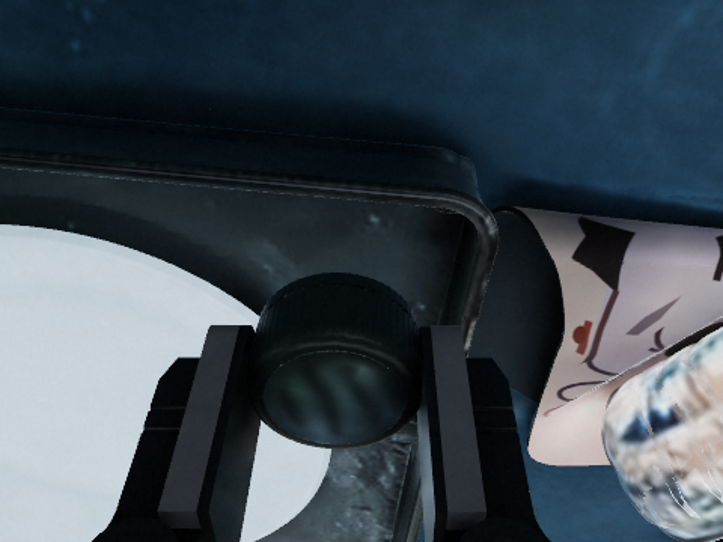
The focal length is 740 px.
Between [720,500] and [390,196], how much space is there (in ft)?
0.501

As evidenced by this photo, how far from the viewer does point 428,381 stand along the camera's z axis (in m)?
0.112

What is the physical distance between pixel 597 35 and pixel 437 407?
14.8cm

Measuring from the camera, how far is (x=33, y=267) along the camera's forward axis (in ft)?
0.855

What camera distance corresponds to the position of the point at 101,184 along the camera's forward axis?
0.248m

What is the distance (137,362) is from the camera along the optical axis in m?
0.299

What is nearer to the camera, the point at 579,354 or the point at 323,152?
the point at 323,152

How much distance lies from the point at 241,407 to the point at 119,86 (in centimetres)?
14.6

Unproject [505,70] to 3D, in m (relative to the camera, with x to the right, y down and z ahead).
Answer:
(0.043, -0.060, 0.220)

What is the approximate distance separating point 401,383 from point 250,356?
2.5cm

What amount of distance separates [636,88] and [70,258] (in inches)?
7.48

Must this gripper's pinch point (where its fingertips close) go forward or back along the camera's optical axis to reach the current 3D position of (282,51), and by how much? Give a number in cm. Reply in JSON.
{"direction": "forward", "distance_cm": 9.3}

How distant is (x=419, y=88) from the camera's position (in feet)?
0.738

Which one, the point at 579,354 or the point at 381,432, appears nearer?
the point at 381,432

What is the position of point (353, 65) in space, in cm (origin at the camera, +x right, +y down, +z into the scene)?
(-0.2, -6.1, 22.1)

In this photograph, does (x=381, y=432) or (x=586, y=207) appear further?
(x=586, y=207)

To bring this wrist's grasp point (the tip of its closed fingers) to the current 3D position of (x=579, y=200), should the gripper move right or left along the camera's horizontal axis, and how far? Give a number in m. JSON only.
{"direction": "right", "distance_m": 0.078}

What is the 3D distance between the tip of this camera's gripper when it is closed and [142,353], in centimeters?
19.0

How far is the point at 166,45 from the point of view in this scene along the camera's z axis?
21.9cm

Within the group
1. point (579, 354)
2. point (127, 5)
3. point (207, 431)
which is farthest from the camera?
point (579, 354)

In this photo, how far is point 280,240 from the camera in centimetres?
26.0

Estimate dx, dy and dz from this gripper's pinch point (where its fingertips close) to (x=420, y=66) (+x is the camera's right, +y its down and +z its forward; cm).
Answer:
(2.2, -8.1, 9.5)

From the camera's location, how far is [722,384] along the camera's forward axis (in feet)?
0.796

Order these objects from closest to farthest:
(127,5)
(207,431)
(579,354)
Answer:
(207,431) < (127,5) < (579,354)

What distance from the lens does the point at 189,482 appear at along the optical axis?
0.099 meters

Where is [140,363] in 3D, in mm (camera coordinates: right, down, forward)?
(-88, 37, 300)

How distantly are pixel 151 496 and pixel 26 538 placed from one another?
30.5cm
